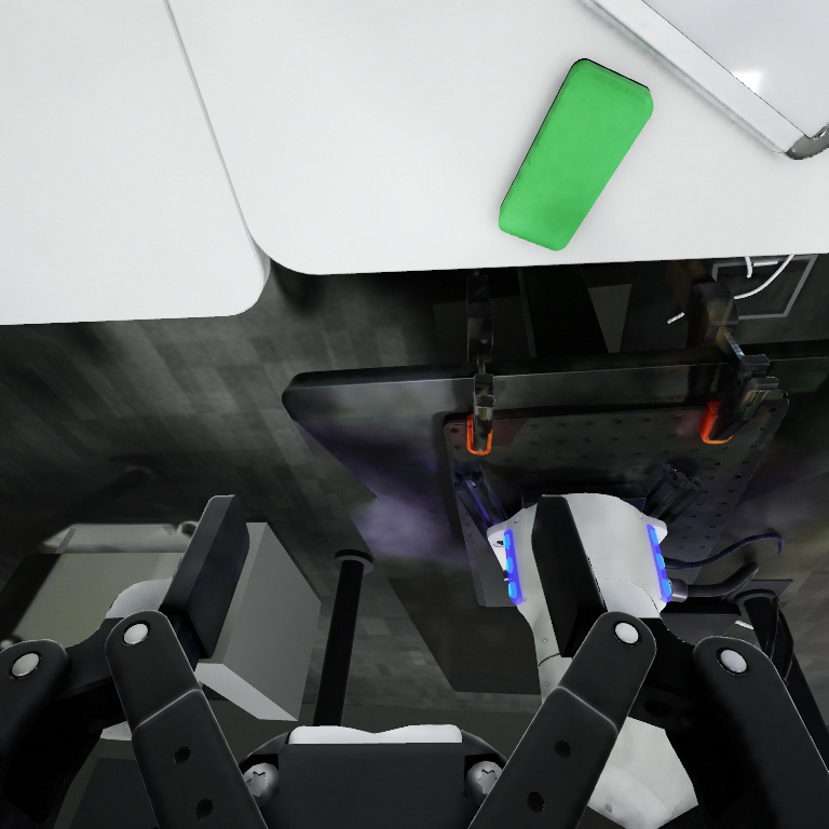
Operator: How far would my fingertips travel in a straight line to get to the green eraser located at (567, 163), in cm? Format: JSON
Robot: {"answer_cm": 27.5}
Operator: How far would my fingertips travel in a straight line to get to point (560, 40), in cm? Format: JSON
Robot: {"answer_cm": 29.7}
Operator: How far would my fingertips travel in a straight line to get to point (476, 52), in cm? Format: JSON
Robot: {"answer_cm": 28.7}
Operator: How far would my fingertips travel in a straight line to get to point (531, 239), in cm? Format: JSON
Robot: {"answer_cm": 27.5}
